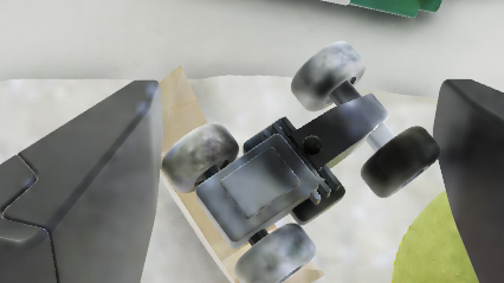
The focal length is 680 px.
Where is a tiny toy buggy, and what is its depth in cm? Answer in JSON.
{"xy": [285, 186], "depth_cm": 9.8}
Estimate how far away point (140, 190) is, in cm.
9.1
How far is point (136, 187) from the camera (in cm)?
8.9
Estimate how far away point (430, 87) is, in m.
0.235
